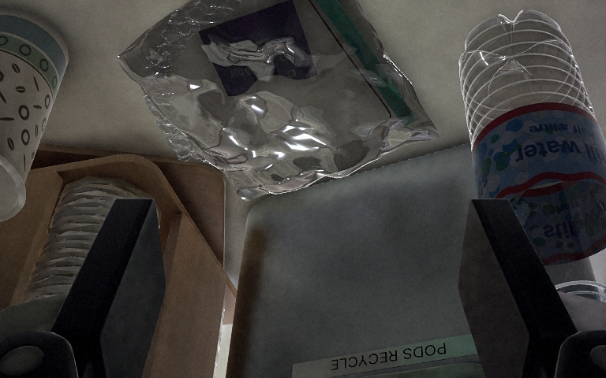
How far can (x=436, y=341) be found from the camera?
0.379m

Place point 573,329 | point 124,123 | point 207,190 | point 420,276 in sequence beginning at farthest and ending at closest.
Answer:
1. point 207,190
2. point 124,123
3. point 420,276
4. point 573,329

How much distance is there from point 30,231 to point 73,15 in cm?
13.8

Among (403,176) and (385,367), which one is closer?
(385,367)

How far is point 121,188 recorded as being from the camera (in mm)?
466

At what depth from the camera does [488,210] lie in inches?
4.58

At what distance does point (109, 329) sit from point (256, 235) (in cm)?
40.6

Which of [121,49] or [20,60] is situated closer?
[20,60]

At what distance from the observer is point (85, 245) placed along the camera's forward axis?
427 millimetres

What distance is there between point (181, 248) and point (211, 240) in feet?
0.259

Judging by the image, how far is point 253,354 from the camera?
0.429 meters

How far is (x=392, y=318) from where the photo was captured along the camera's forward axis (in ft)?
1.317

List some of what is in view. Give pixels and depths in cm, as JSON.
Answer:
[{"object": "clear plastic bag", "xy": [301, 61], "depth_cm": 38.9}]

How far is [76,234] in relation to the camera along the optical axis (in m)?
0.431

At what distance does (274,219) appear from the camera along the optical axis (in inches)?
19.66

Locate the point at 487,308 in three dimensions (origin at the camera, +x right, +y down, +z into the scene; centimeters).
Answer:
(3.0, 2.0, 11.0)

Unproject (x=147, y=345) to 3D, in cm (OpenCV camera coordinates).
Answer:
(-2.7, 2.7, 11.6)

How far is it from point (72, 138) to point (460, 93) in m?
0.273
